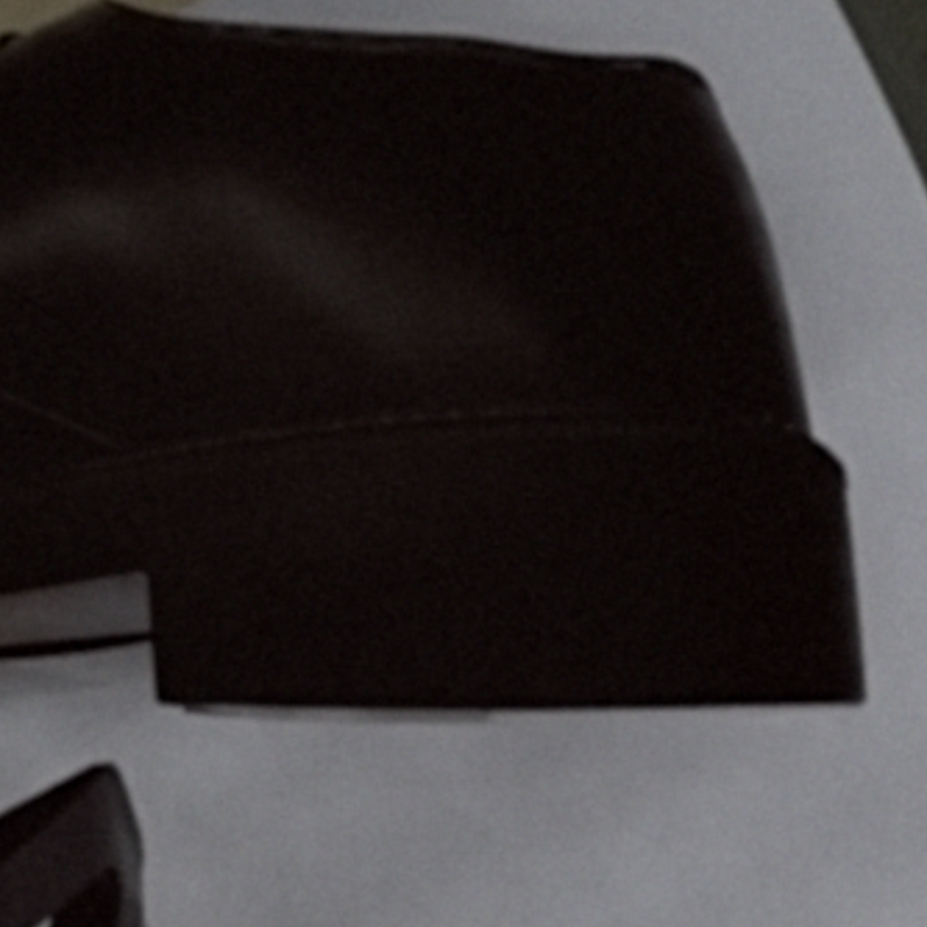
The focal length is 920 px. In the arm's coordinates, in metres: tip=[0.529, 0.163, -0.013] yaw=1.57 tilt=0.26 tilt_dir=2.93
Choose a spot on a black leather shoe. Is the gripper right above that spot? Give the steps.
Black leather shoe: at (101, 368)
Spot straight below the gripper: (525, 721)
Offset right in the image ≈ -0.046 m
Offset up in the image ≈ 0.050 m
Image right, in the arm's axes = (cos(yaw), sin(yaw)) = (cos(1.57), sin(1.57)) = (0.001, 1.000)
Image up, in the arm's axes = (-sin(yaw), cos(yaw)) = (-1.000, 0.001)
Move = offset right × image right + offset up × image up = -0.046 × (0.001, 1.000) + 0.050 × (-1.000, 0.001) = (-0.050, -0.046) m
Goal = tip + move = (0.529, 0.163) + (-0.050, -0.046) = (0.479, 0.117) m
Length of the move = √((-0.050)² + (-0.046)²) = 0.068 m
Lined up (within 0.02 m)? 0.068 ≥ 0.02, so no
